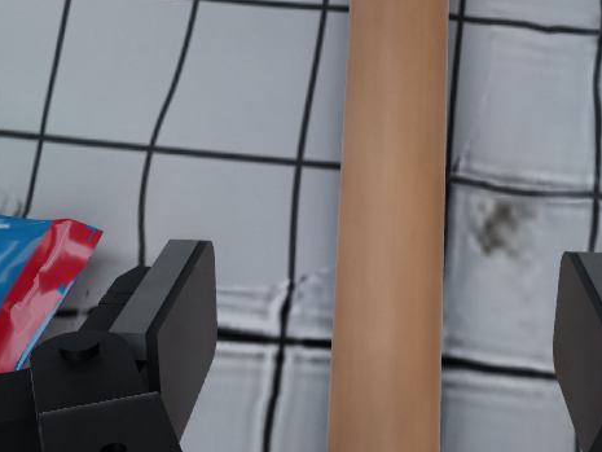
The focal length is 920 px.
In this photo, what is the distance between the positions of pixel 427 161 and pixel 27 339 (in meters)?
0.10

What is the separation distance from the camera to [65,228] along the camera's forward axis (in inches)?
8.99

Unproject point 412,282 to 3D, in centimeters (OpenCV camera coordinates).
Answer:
(2.6, 1.3, 21.2)

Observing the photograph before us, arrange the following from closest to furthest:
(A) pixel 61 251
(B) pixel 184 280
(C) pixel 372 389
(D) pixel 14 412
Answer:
(D) pixel 14 412
(B) pixel 184 280
(C) pixel 372 389
(A) pixel 61 251

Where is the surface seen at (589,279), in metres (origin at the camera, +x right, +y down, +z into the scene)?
(0.043, 0.008, 0.137)

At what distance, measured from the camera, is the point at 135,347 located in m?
0.12

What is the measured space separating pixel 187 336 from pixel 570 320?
6.0 cm

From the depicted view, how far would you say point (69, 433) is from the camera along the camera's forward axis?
9.0cm

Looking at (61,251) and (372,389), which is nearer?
(372,389)

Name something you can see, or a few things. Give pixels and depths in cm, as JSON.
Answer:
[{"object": "wooden stick", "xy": [401, 201], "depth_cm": 21.6}]

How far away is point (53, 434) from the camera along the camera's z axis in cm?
8.9

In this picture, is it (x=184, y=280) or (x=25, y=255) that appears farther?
(x=25, y=255)

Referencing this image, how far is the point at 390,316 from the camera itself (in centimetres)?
21.0

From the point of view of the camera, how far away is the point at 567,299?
0.15 metres

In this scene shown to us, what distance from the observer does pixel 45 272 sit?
225mm

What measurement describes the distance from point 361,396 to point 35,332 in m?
0.08

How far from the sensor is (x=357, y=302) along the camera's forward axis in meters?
0.21

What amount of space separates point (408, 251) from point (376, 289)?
0.038 feet
